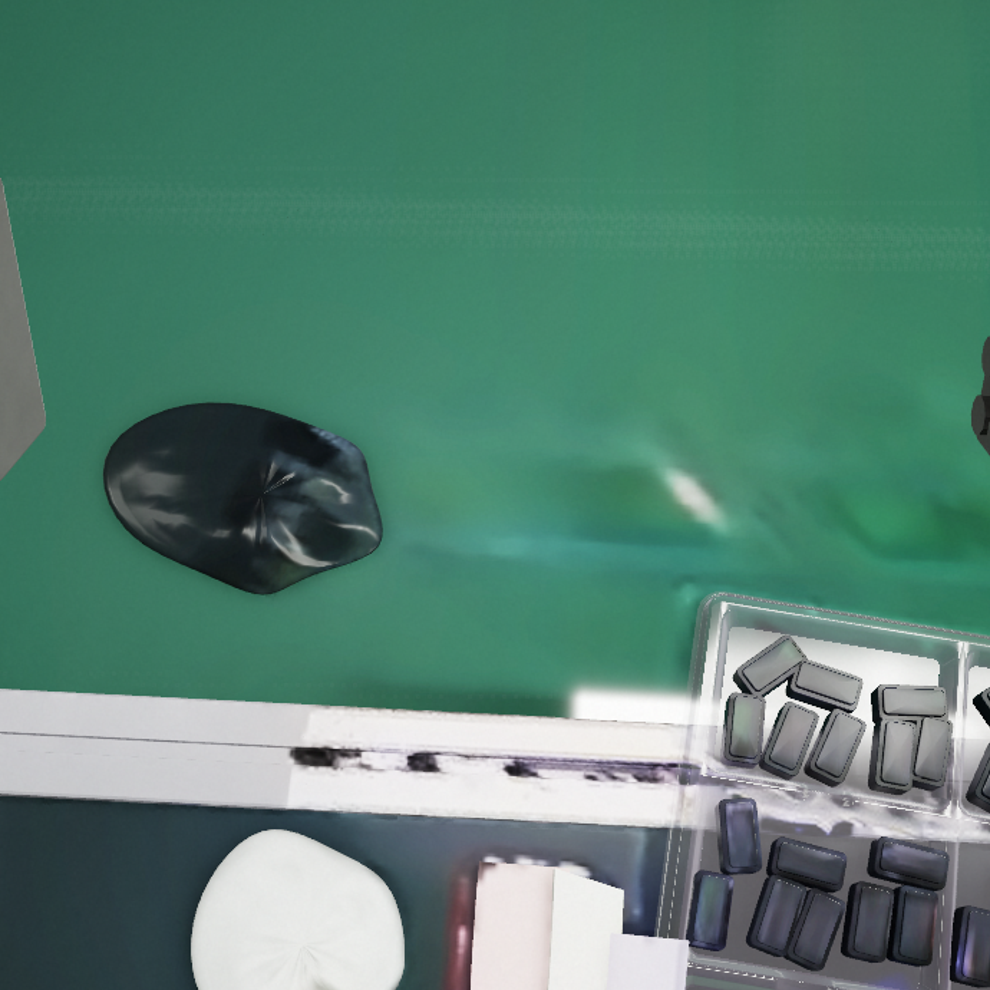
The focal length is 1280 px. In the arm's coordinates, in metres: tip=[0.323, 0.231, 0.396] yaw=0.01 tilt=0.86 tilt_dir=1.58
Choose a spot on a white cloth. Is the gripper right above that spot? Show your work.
White cloth: at (279, 888)
Going straight down, the gripper lands at: (514, 862)
Error right in the image ≈ -0.087 m
Error up in the image ≈ -0.012 m
Image right, in the arm's axes = (cos(yaw), sin(yaw)) = (cos(0.01), sin(0.01)) = (1.000, 0.010)
Image up, in the arm's axes = (-sin(yaw), cos(yaw)) = (-0.010, 1.000)
Move = error right × image right + error up × image up = -0.087 × (1.000, 0.010) + (-0.012) × (-0.010, 1.000) = (-0.087, -0.013) m
New position = tip + move = (0.323, 0.231) + (-0.087, -0.013) = (0.236, 0.218) m
Length of the move = √((-0.087)² + (-0.013)²) = 0.088 m
Lined up (within 0.02 m)? 0.088 ≥ 0.02, so no
